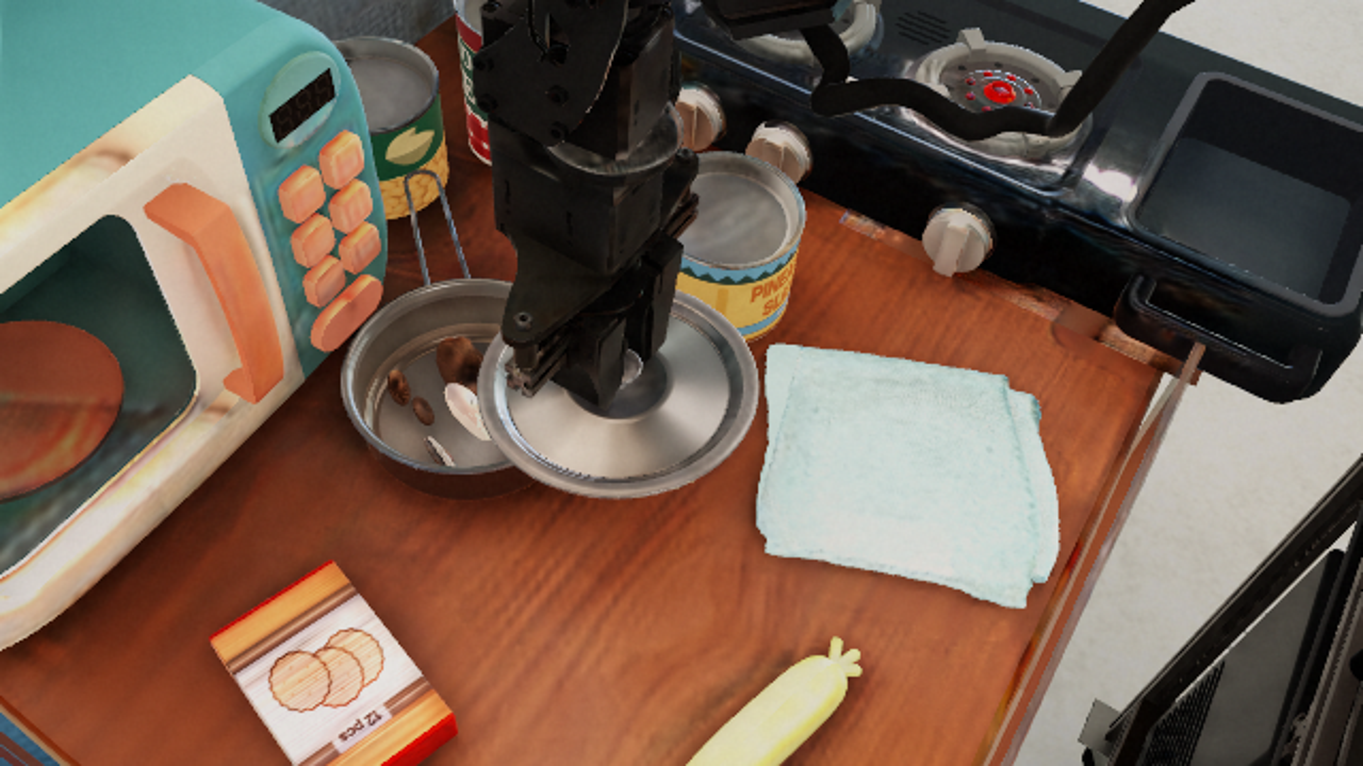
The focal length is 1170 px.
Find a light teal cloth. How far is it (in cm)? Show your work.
Location: (846, 424)
Edges: (765, 453), (1055, 498)
Span in the image = sqrt((1055 - 765)^2 + (498 - 453)^2) = 293 px
True span: about 11.8 cm
Depth = focal length * true span / span in the image = 1170 * 11.8 / 293 = 47.1 cm
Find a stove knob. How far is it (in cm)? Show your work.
Location: (970, 239)
Edges: (922, 244), (987, 244)
Span in the image = 987 - 922 = 65 px
True span: about 3.1 cm
Depth = focal length * true span / span in the image = 1170 * 3.1 / 65 = 55.8 cm
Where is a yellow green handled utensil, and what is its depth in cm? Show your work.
Location: (780, 718)
Edges: (759, 693), (802, 740)
Span in the image = sqrt((802 - 759)^2 + (740 - 693)^2) = 64 px
True span: about 2.1 cm
Depth = focal length * true span / span in the image = 1170 * 2.1 / 64 = 38.4 cm
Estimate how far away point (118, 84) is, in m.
0.359
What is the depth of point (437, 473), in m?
0.433
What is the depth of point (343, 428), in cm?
46.9
